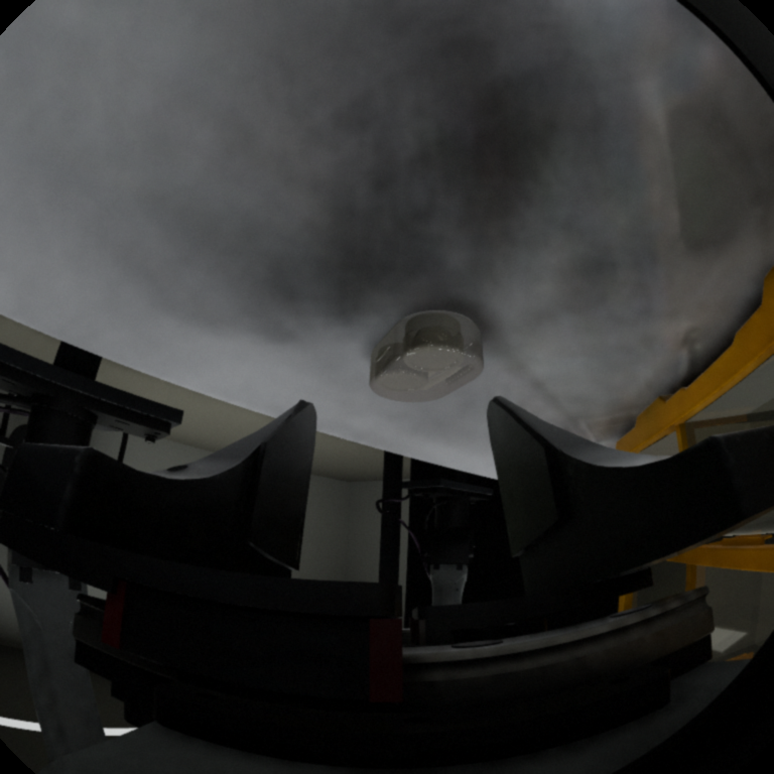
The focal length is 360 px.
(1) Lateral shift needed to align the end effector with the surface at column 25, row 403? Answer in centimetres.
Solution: 29.6 cm to the left
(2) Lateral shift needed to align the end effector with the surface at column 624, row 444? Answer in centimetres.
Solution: 22.0 cm to the right
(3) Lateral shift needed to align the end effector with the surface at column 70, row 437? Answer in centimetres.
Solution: 25.1 cm to the left
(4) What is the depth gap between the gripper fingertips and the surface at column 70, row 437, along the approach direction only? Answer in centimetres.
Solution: 0.9 cm
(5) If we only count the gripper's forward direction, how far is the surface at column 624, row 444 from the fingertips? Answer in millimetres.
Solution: 44 mm
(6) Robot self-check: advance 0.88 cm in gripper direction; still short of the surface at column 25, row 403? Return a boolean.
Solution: true
